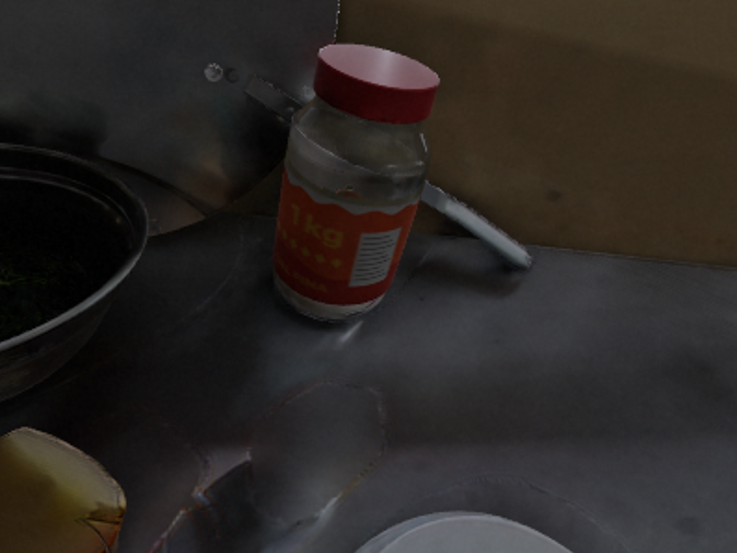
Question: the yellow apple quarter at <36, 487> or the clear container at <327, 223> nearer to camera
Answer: The yellow apple quarter

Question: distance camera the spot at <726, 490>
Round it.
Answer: Approx. 32 cm

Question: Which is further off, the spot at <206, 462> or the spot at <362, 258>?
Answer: The spot at <362, 258>

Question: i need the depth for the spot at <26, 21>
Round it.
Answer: Approx. 29 cm

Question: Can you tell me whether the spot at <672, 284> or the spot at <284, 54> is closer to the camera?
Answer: The spot at <284, 54>

